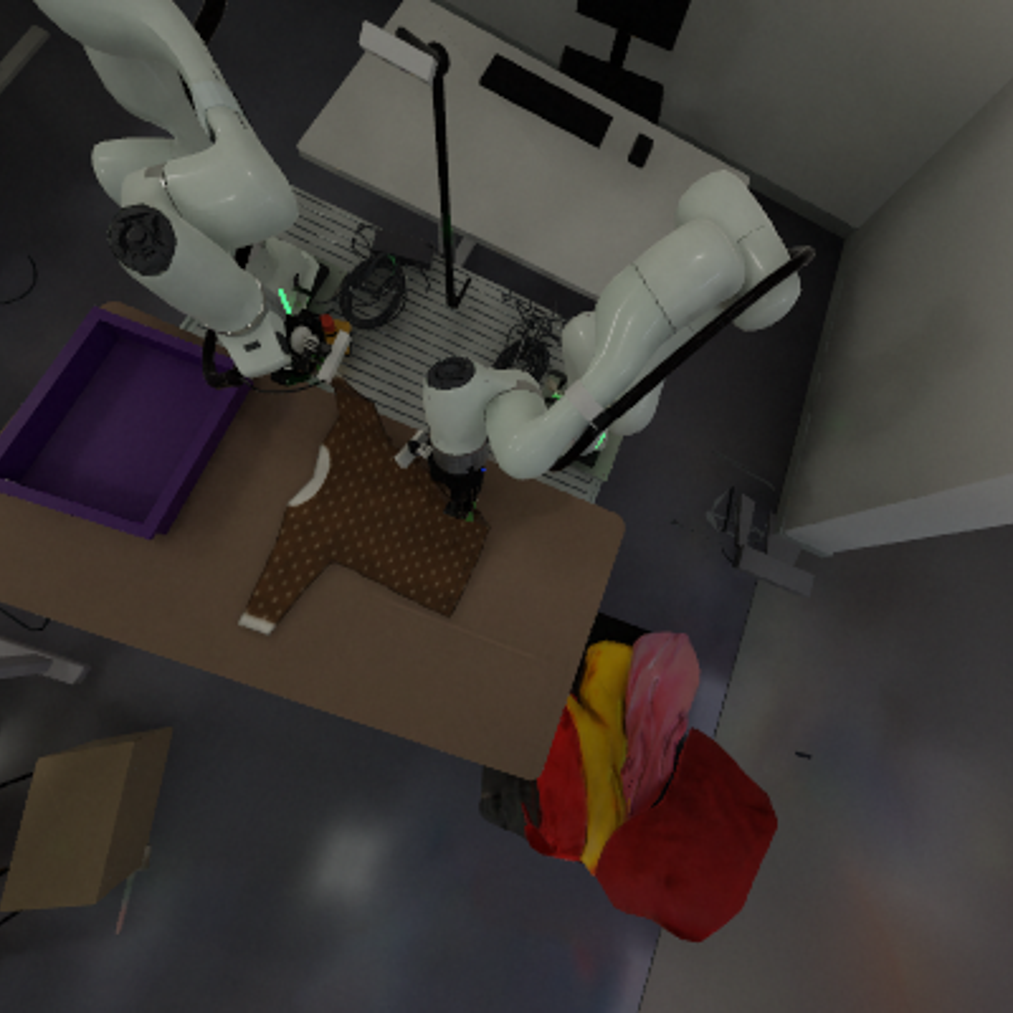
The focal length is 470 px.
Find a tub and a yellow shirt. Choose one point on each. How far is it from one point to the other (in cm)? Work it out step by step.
Tub: pixel (135, 459), depth ~ 92.7 cm
Yellow shirt: pixel (601, 728), depth ~ 135.3 cm
Offset in the image plane ~ 118.1 cm
Depth offset = 135.3 - 92.7 = 42.6 cm
Total distance = sqrt(offset in the image plane**2 + depth offset**2) = sqrt(118.1**2 + 42.6**2) = 125.5 cm
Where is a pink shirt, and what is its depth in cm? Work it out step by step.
Position in the image: (649, 743)
Edge pixels: (655, 802), (665, 633)
Apparent size = sqrt((665 - 655)**2 + (802 - 633)**2) = 169 px
True size ~ 48.1 cm
Depth = focal length * true size / apparent size = 470 * 48.1 / 169 = 133.8 cm
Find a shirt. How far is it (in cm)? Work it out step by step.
Position in the image: (355, 462)
Edge pixels: (291, 498), (473, 568)
Apparent size = sqrt((473 - 291)**2 + (568 - 498)**2) = 195 px
True size ~ 39.6 cm
Depth = focal length * true size / apparent size = 470 * 39.6 / 195 = 95.4 cm
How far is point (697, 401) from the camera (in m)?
2.274
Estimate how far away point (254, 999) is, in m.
1.459
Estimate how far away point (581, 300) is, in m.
2.249
